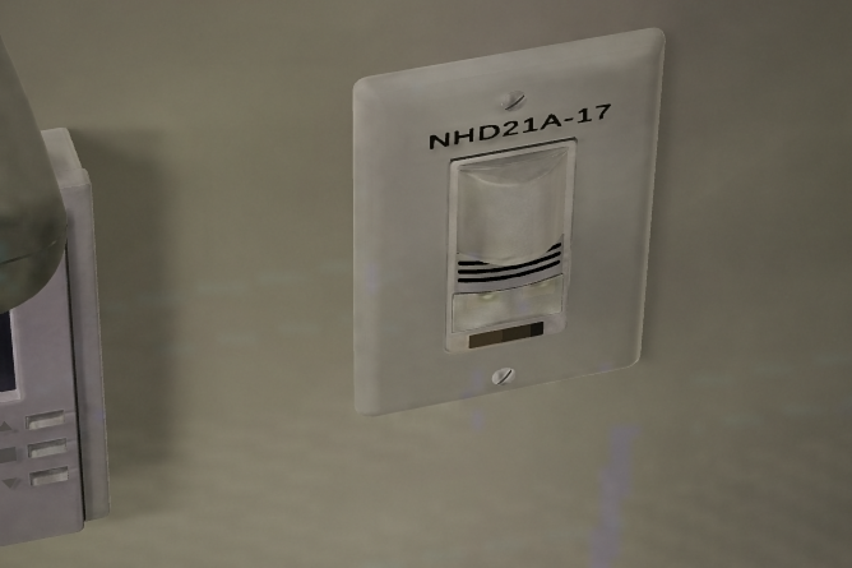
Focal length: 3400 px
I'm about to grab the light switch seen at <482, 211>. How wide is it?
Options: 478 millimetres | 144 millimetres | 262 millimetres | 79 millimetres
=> 79 millimetres
